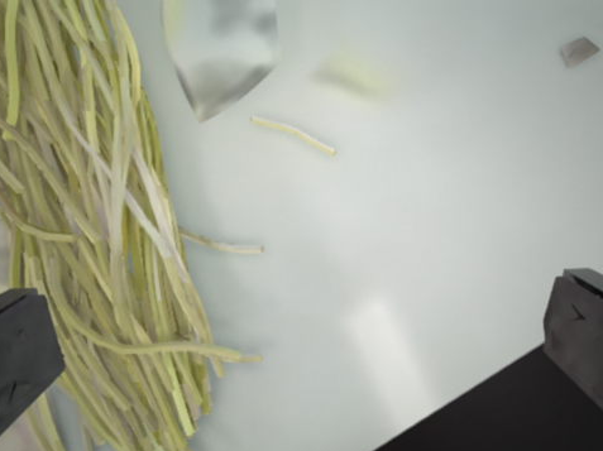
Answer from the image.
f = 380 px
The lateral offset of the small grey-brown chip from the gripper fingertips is 19 cm right.
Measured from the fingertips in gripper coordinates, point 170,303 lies 8 cm left, 7 cm down and 14 cm forward.
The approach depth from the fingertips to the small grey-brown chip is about 23 cm.
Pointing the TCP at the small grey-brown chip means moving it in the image up.
